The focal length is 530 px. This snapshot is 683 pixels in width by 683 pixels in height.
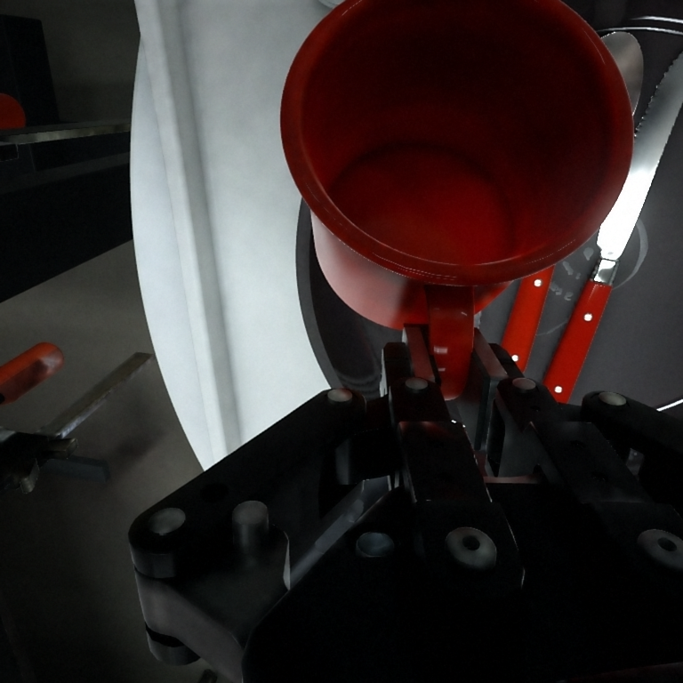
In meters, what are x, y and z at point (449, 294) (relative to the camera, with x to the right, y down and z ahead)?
(0.029, -0.013, 0.145)

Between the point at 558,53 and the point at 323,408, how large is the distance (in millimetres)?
121

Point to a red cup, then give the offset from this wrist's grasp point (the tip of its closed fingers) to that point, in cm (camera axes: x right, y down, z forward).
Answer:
(416, 204), offset (0.0, -6.0, 4.4)

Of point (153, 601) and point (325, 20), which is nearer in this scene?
point (153, 601)

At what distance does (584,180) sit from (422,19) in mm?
67

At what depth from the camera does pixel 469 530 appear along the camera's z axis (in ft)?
0.232

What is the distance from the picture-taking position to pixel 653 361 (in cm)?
32.6

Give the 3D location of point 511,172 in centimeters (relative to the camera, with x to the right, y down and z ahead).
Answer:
(6.4, -6.4, 20.2)

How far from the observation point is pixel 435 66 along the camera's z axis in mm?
176

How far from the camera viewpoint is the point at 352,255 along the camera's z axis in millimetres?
153

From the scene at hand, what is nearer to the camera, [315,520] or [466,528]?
[466,528]

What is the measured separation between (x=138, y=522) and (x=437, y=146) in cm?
18.8

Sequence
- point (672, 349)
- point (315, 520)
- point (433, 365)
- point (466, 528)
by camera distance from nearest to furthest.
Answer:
point (466, 528)
point (315, 520)
point (433, 365)
point (672, 349)

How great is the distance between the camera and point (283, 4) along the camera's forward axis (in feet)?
0.944

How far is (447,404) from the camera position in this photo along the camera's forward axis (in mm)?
362

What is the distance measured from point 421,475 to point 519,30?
0.135 meters

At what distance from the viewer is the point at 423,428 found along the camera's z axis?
100 millimetres

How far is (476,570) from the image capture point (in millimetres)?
66
